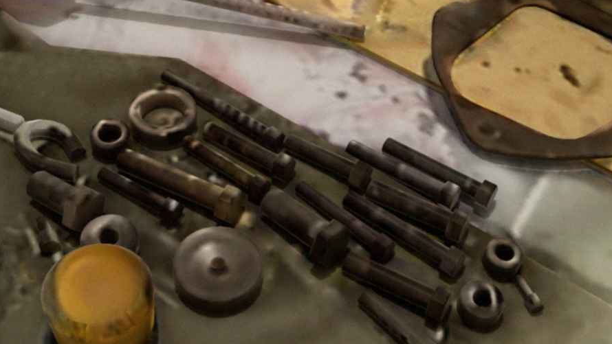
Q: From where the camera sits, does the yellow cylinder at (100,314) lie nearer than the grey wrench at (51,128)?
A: yes
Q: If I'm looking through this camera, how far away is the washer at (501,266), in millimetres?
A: 291 millimeters
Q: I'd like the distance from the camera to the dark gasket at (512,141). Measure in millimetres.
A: 330 millimeters
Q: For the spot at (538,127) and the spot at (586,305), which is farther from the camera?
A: the spot at (538,127)
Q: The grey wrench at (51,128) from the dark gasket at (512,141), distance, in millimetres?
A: 163 millimeters
